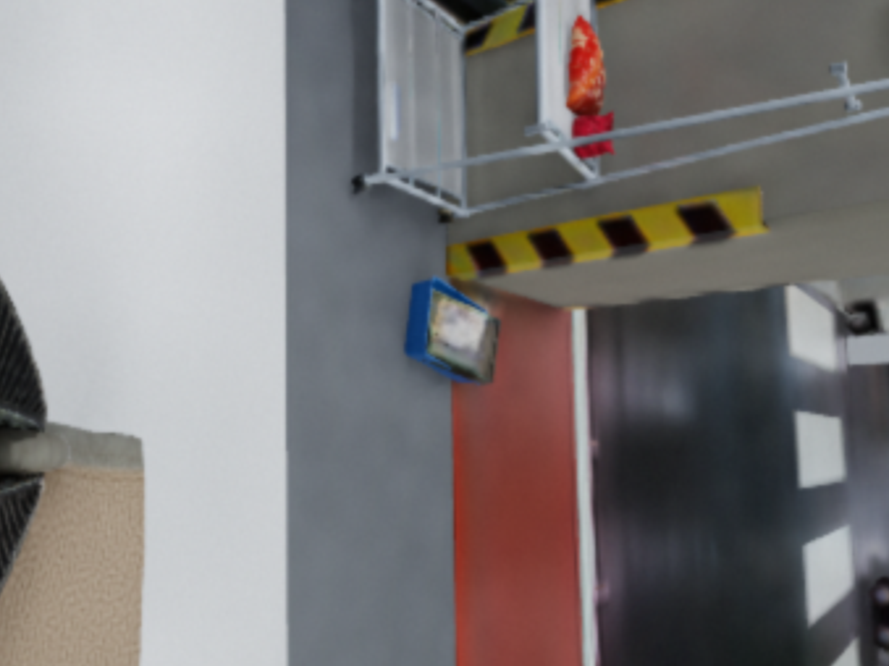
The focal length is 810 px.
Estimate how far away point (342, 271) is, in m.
1.906
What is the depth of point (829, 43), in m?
1.712
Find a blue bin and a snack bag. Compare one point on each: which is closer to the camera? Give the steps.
Blue bin: at (457, 344), depth ≈ 208.7 cm
Snack bag: at (586, 85), depth ≈ 181.2 cm
Depths: 181.2 < 208.7
Closer: snack bag
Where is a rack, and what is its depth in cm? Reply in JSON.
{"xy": [415, 114], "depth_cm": 205.3}
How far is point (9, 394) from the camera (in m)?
0.172
